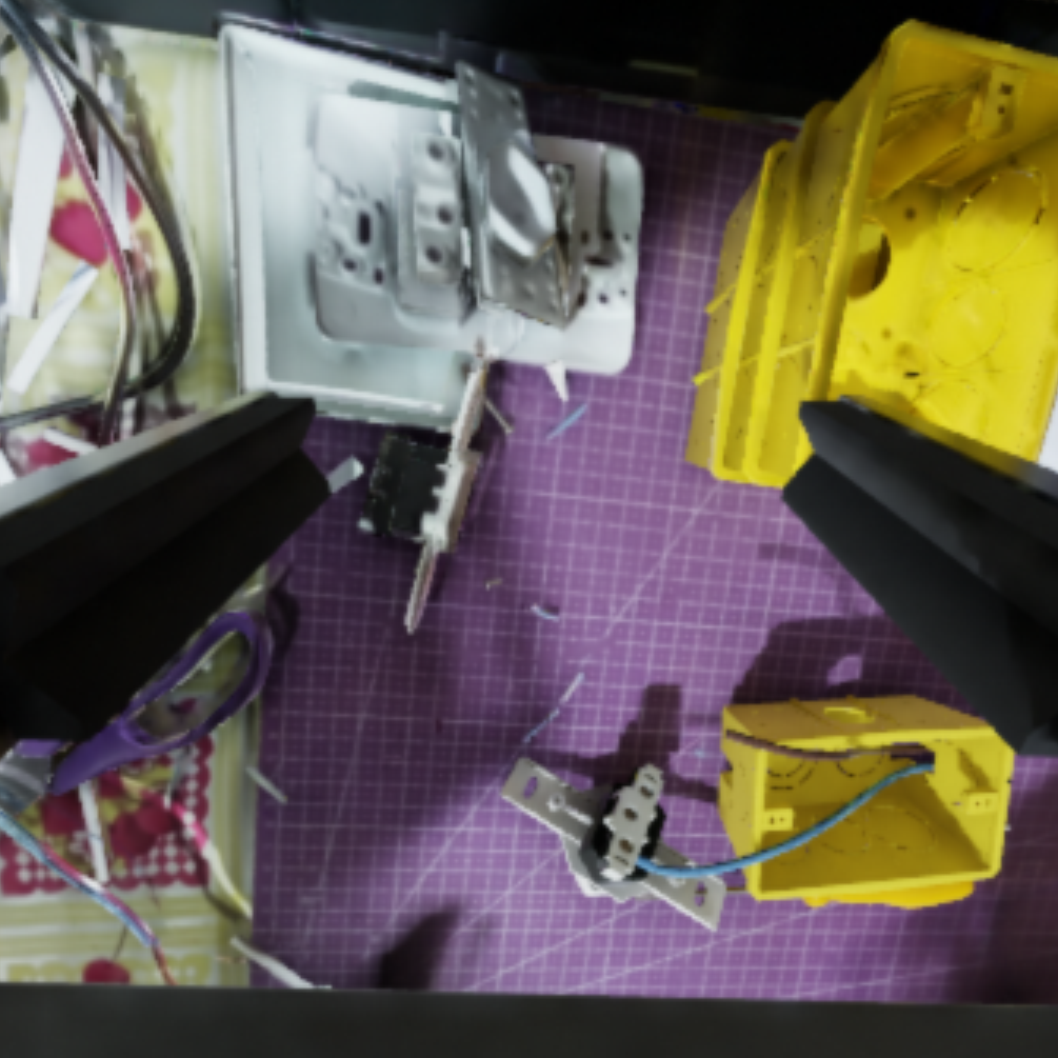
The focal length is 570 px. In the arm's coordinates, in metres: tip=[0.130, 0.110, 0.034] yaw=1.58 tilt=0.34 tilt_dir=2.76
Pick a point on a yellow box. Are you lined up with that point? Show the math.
Yellow box: pixel (933, 102)
Going straight down, the gripper lands at: (523, 439)
Error right in the image ≈ 0.097 m
Error up in the image ≈ 0.082 m
Image right, in the arm's axes = (cos(yaw), sin(yaw)) = (cos(1.58), sin(1.58)) = (-0.009, 1.000)
Image up, in the arm's axes = (-sin(yaw), cos(yaw)) = (-1.000, -0.009)
Move = error right × image right + error up × image up = 0.097 × (-0.009, 1.000) + 0.082 × (-1.000, -0.009) = (-0.083, 0.096) m
New position = tip + move = (0.130, 0.110) + (-0.083, 0.096) = (0.047, 0.206) m
Distance to move = √((-0.083)² + 0.096²) = 0.127 m
Lined up (within 0.02 m)? 0.127 ≥ 0.02, so no
